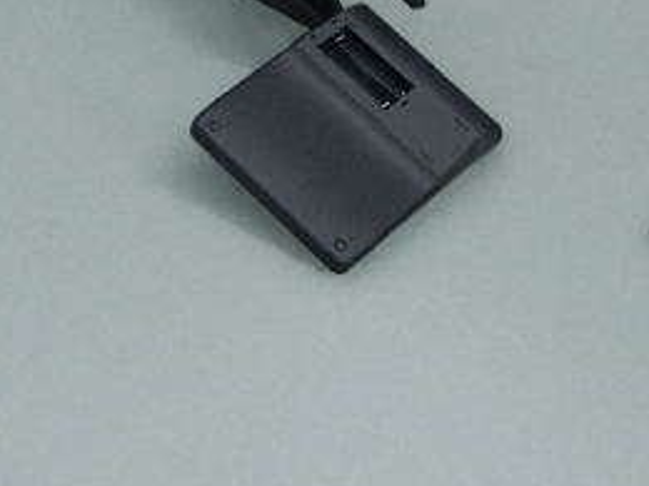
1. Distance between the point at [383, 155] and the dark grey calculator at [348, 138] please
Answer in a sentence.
distance from the point at [383, 155] to the dark grey calculator at [348, 138] is roughly 2.1 cm
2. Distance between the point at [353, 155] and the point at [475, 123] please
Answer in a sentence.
distance from the point at [353, 155] to the point at [475, 123] is roughly 8.1 cm
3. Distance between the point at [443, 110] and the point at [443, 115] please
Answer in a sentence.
distance from the point at [443, 110] to the point at [443, 115] is roughly 0.3 cm
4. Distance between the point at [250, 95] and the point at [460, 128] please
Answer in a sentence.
distance from the point at [250, 95] to the point at [460, 128] is roughly 11.8 cm
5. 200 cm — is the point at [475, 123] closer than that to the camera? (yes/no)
yes
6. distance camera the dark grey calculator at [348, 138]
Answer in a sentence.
The depth of the dark grey calculator at [348, 138] is 100.4 cm.
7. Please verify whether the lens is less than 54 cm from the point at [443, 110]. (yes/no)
no
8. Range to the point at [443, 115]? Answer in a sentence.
The range from the camera to the point at [443, 115] is 102.1 cm.
